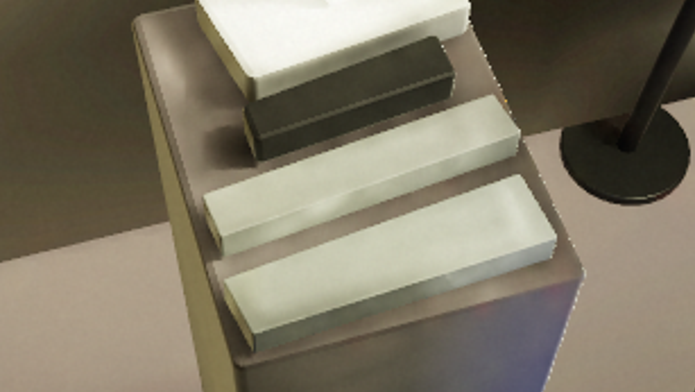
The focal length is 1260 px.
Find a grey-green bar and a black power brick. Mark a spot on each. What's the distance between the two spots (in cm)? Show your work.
Grey-green bar: at (245, 223), depth ≈ 62.2 cm
Black power brick: at (290, 132), depth ≈ 65.1 cm
Difference in the image plane ≈ 5.2 cm
Depth difference = 65.1 - 62.2 = 2.9 cm
Straight-line distance = √(difference in the image plane² + depth difference²) = √(5.2² + 2.9²) = 6.0 cm
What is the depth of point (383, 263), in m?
0.613
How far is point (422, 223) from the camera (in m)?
0.625
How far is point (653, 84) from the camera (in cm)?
125.1
